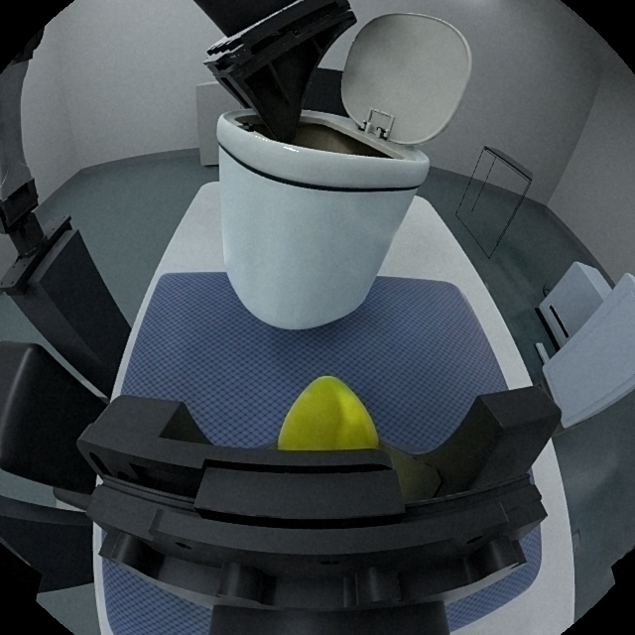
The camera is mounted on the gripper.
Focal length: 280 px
Q1. Relative to the camera, is the point at (406, 241) nearer than the white trash bin near (331, 194)?
a) No b) Yes
A1. a)

Q2. Estimate the camera's range to the point at (74, 234).
a) 0.355 metres b) 0.143 metres c) 0.225 metres
A2. a)

Q3. From the camera's viewpoint, is the point at (208, 388) closer in than the point at (230, 207)?
a) No b) Yes
A3. a)

Q4. Tell me how far it is between the point at (230, 207) and the point at (406, 241).
a) 0.433 metres b) 0.771 metres
A4. a)

Q5. Which of the point at (305, 279) and the point at (587, 413) is the camera farther from?
a) the point at (305, 279) b) the point at (587, 413)
A5. b)

Q6. Roughly how far is the point at (208, 388) from the point at (305, 279) in the actual scene?
a) 0.016 metres b) 0.069 metres c) 0.034 metres d) 0.140 metres
A6. d)

